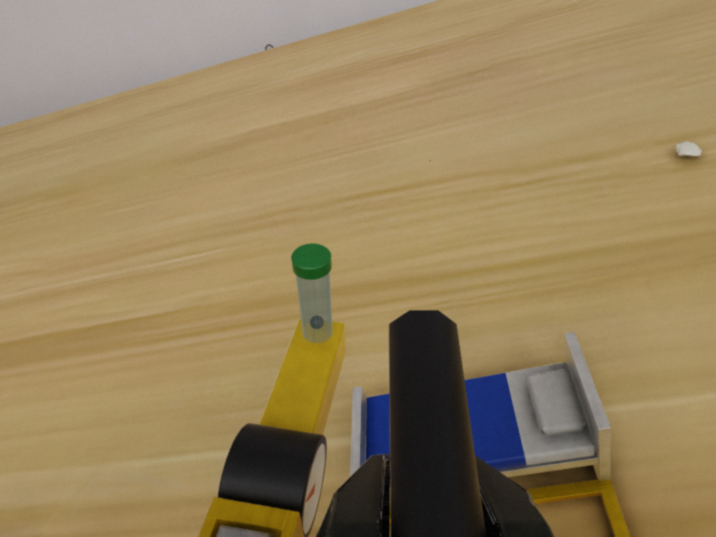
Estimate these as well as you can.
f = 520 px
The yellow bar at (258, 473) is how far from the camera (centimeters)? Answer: ~11.6cm
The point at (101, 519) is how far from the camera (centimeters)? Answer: ~31.8cm
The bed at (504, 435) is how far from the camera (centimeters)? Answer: ~24.0cm
